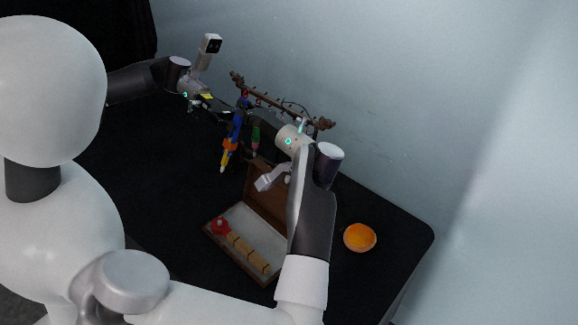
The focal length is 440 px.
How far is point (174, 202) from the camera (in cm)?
137.5
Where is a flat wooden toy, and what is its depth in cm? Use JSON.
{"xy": [217, 227], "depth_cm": 128.6}
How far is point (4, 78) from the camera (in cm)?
52.0
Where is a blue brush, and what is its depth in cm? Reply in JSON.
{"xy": [232, 145], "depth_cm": 104.9}
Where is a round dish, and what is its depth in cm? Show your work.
Location: (359, 240)
Opposite edges: (345, 230), (374, 245)
Span in the image = √((374 - 345)² + (245 - 230)²) = 33 px
True span ≈ 9.6 cm
Depth = focal length · true span / span in the image = 440 · 9.6 / 33 = 128.0 cm
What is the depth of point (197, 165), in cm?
149.7
